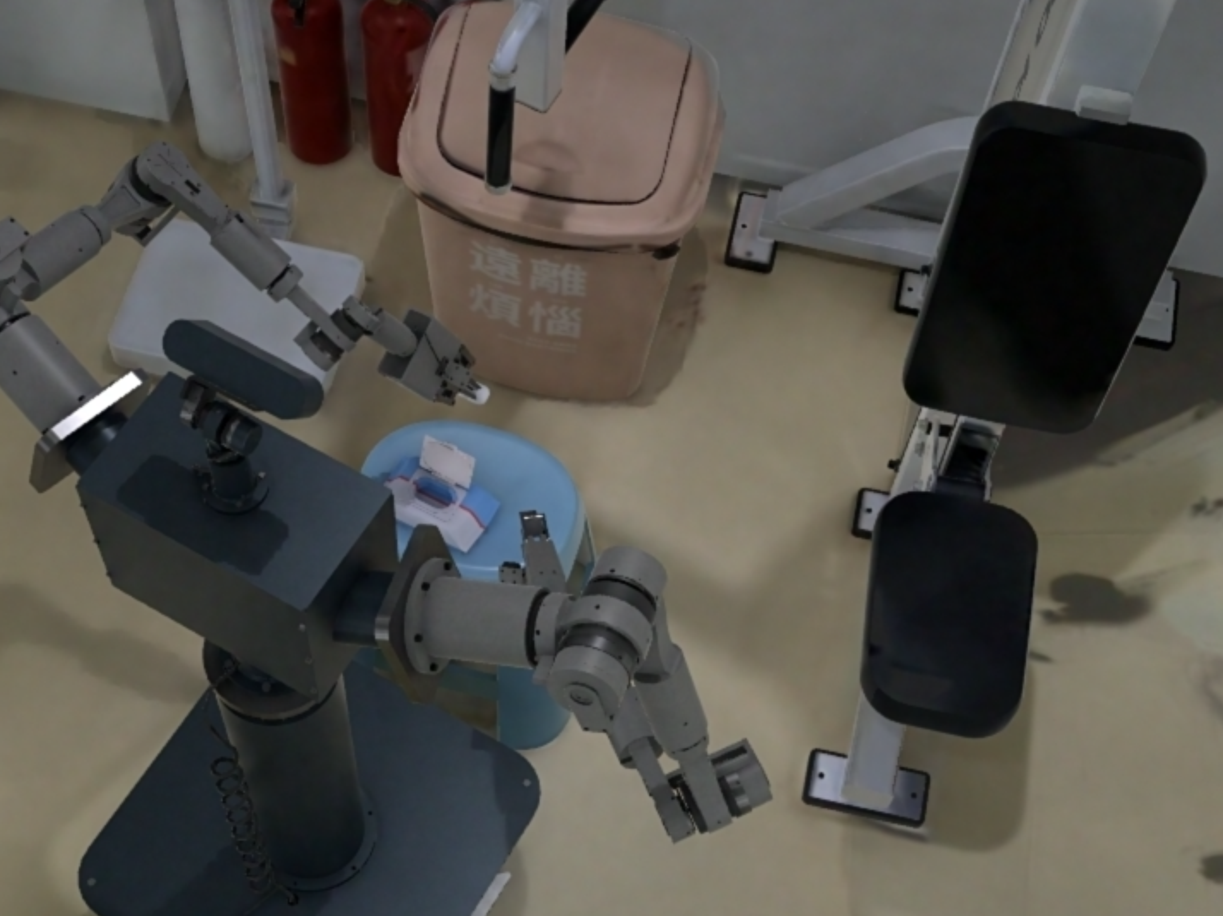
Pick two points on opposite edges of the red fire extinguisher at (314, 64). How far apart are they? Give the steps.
Actual span ≈ 12.8 cm
Edge pixels: (277, 68), (347, 62)
Span in the image = √((347 − 277)² + (68 − 62)²) = 70 px
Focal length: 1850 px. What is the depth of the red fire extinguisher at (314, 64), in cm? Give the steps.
Depth = focal length × actual span ÷ span in the image = 1850 × 12.8 ÷ 70 = 338.3 cm
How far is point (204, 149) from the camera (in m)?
3.576
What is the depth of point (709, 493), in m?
3.288
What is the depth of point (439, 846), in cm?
271.1
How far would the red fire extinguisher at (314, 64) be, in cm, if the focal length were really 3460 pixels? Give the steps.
Depth = focal length × actual span ÷ span in the image = 3460 × 12.8 ÷ 70 = 632.7 cm
